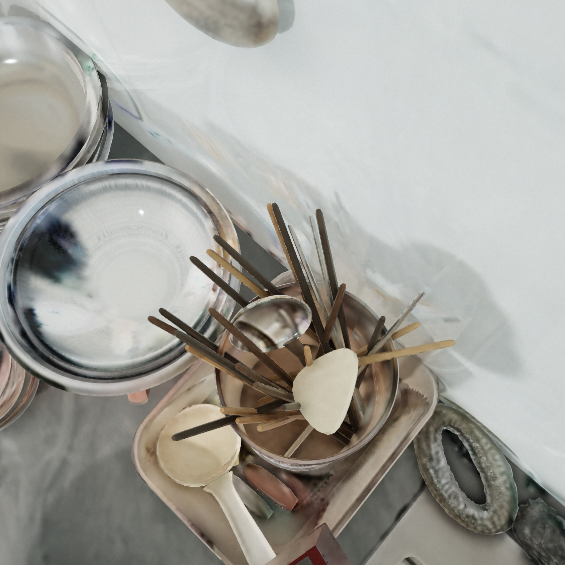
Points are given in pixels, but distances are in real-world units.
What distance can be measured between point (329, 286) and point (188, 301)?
150mm

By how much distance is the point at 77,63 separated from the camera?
52.4cm

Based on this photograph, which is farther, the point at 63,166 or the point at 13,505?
the point at 13,505

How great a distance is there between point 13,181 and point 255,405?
1.071 ft

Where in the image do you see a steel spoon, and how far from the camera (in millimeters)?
[278, 325], 377 millimeters

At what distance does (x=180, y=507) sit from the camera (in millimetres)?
441

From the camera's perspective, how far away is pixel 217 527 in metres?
0.458

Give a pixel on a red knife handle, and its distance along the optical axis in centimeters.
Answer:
(259,477), 49.3 centimeters

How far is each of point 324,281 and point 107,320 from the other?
218 mm

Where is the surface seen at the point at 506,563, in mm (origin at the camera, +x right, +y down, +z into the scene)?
(201, 252, 468)

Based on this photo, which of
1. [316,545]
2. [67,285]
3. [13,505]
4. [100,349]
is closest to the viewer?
[316,545]

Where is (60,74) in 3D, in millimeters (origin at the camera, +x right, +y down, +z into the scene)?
(-231, -216, 557)

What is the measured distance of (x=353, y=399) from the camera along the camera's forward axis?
46.2 cm

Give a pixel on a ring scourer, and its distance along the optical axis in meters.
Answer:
(497, 465), 0.471 meters

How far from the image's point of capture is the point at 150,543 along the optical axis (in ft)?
1.623

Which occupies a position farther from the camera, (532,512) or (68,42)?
(68,42)

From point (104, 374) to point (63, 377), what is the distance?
33 millimetres

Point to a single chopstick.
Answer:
(331, 271)

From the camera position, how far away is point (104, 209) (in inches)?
19.31

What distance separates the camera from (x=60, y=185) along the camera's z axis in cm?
47.7

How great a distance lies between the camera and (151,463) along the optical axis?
18.51 inches
